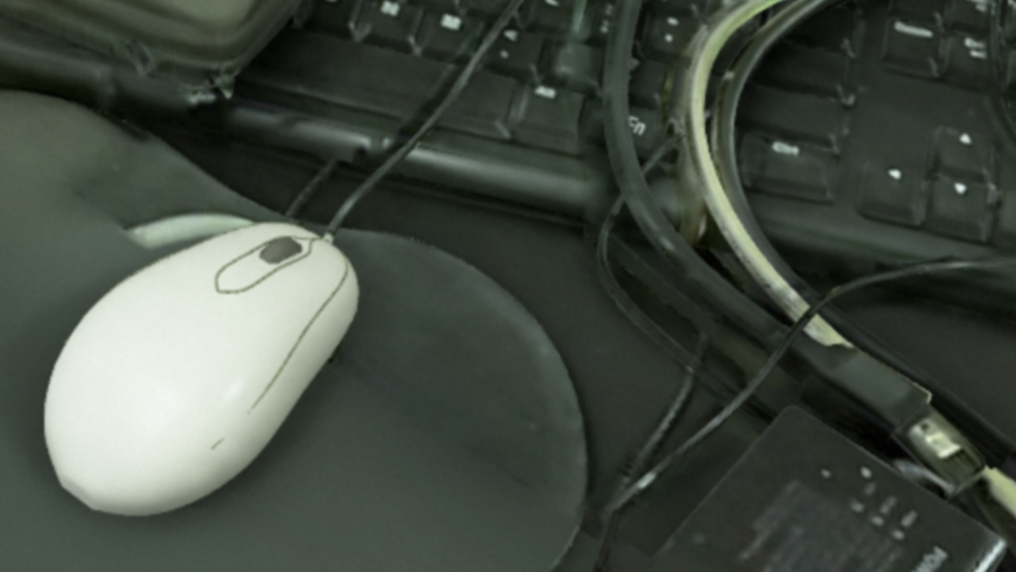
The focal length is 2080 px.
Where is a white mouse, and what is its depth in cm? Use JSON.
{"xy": [221, 358], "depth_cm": 51.1}
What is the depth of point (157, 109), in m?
0.613
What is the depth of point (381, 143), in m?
0.603
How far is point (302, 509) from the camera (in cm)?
52.1
